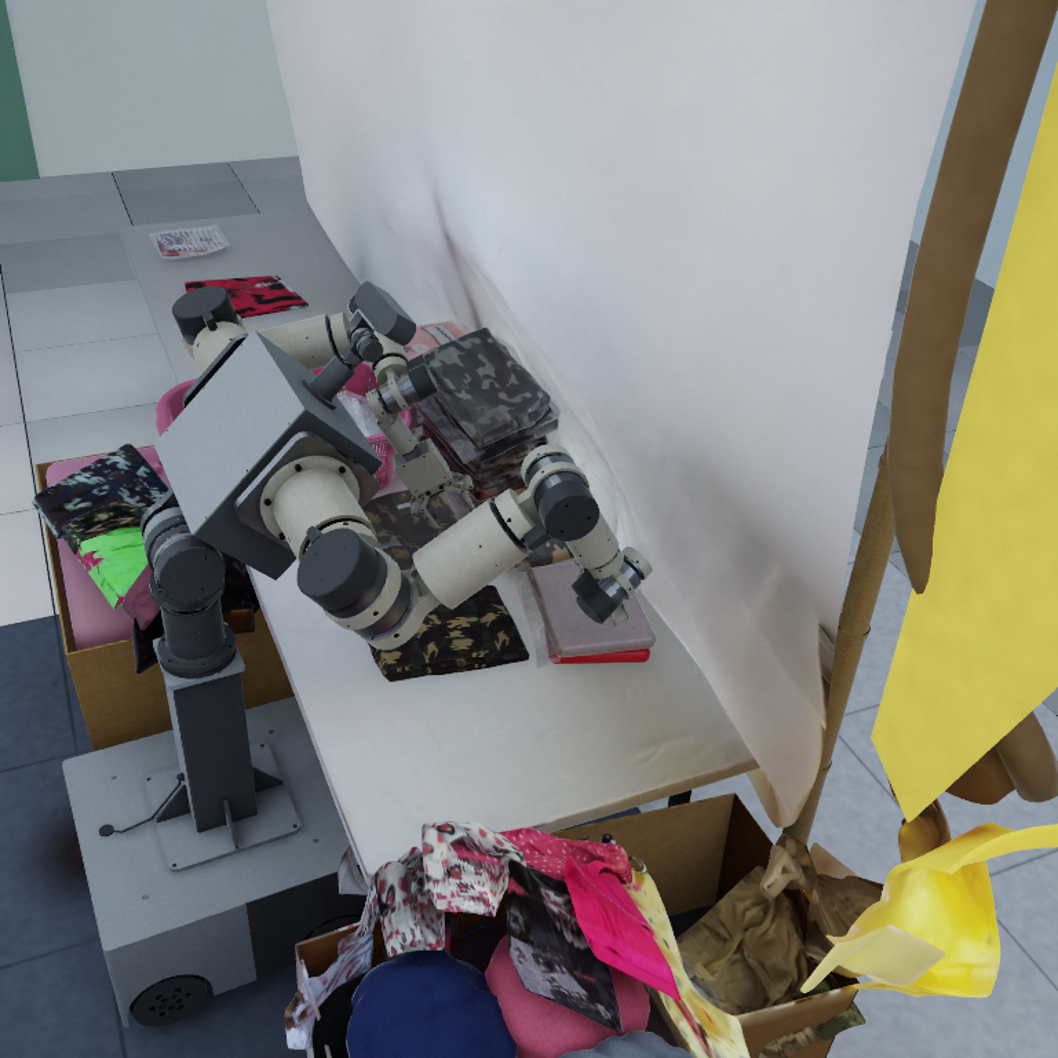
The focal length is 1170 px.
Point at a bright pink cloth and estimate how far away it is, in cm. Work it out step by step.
Pixel: (610, 903)
Edges: (566, 857), (654, 988)
Apparent size = √((654 - 566)² + (988 - 857)²) = 158 px
Actual size ≈ 20.8 cm
Distance from the camera = focal length × actual size / apparent size = 1170 × 20.8 / 158 = 154.0 cm
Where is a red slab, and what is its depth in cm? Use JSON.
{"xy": [630, 655], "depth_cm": 218.5}
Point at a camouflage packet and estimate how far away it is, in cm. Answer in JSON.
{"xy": [478, 393], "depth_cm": 257.4}
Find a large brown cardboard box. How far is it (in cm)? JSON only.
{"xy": [323, 947], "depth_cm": 164.3}
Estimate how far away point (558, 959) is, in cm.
150.2
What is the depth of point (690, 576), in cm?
189.0
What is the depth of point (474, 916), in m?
1.74
